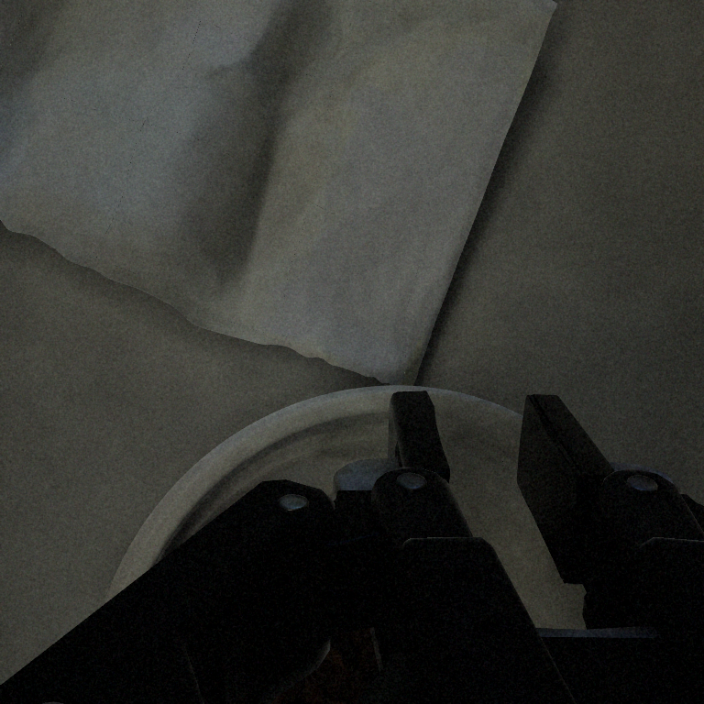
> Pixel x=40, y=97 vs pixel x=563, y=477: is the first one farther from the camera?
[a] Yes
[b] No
a
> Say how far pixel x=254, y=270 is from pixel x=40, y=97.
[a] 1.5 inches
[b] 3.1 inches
b
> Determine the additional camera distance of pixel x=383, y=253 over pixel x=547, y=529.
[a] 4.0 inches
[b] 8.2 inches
a
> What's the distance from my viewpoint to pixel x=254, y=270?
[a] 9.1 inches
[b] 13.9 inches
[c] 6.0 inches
a
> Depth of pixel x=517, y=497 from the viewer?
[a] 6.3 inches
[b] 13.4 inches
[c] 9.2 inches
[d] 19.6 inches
c
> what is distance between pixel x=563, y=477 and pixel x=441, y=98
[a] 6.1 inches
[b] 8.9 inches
a
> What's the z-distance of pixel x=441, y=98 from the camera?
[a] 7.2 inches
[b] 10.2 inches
b
